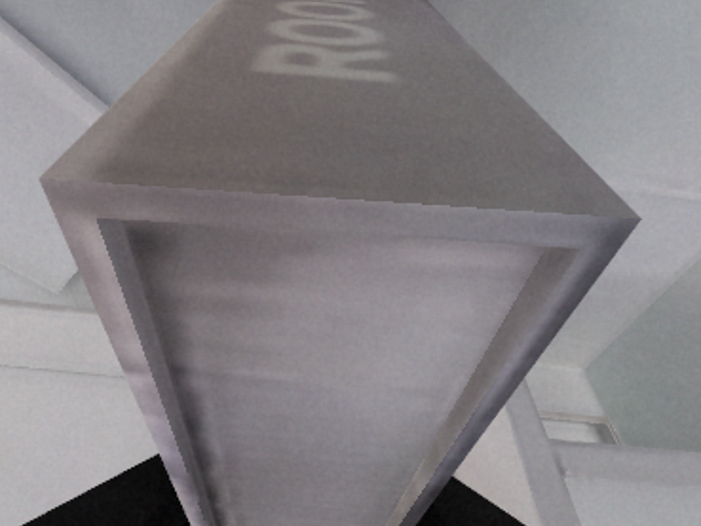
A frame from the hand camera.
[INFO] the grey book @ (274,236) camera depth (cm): 3.2
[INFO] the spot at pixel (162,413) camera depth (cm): 4.1
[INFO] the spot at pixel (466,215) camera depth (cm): 2.9
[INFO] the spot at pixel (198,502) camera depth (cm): 5.7
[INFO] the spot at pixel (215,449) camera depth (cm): 5.3
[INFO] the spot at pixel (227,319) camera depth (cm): 3.8
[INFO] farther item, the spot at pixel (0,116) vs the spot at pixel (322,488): spot at pixel (0,116)
